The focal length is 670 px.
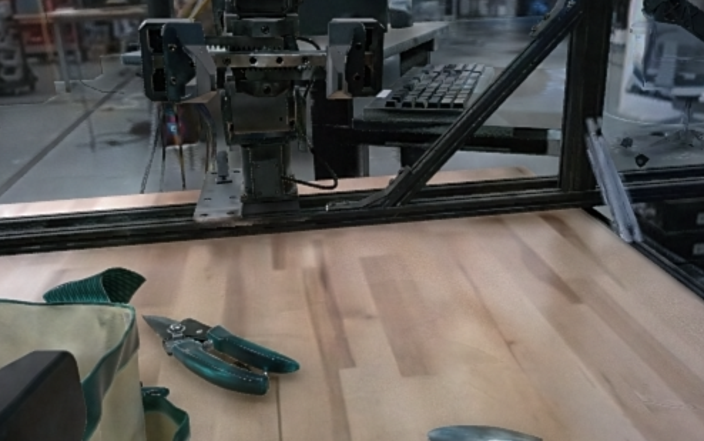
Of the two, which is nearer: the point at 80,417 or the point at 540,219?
the point at 80,417

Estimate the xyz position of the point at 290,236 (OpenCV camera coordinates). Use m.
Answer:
(-0.068, 0.017, 0.737)

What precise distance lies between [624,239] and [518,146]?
311 mm

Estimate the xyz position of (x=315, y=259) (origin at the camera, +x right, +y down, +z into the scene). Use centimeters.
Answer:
(-3.7, 3.9, 67.7)

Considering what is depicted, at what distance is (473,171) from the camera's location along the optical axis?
934 mm

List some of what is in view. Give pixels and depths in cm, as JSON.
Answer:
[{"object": "pruning shears", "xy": [185, 334], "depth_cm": 52.5}, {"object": "keyboard", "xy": [429, 83], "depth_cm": 115.5}]

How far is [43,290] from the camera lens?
2.076 ft

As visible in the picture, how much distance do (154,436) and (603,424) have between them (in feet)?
0.910

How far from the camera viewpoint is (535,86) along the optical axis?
49.09 inches

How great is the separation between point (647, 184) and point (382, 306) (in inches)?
16.17

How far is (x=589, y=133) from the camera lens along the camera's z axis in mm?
754

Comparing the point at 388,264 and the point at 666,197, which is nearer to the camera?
the point at 388,264

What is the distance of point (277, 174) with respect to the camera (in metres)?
0.721

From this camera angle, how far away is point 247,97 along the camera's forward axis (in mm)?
682

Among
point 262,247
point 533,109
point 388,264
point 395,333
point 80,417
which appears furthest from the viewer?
point 533,109

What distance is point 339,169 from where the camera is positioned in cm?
109.9

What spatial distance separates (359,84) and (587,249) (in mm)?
306

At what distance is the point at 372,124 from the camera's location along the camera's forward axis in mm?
1026
